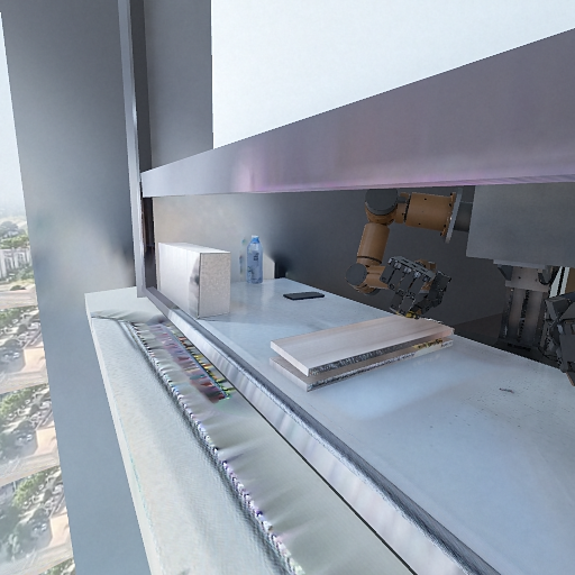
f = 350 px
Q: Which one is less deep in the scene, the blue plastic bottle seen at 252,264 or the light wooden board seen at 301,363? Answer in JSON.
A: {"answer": "light wooden board"}
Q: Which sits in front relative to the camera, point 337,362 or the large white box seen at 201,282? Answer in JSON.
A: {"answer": "point 337,362"}
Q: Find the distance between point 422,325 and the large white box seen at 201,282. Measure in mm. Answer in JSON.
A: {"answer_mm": 729}
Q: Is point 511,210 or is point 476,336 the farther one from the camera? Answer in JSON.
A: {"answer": "point 476,336"}
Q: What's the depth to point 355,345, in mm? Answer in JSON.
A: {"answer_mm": 891}
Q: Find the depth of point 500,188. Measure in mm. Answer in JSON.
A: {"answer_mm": 1177}
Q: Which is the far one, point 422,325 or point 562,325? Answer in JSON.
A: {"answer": "point 422,325"}
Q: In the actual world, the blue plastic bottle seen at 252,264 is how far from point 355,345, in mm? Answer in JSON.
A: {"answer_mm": 994}
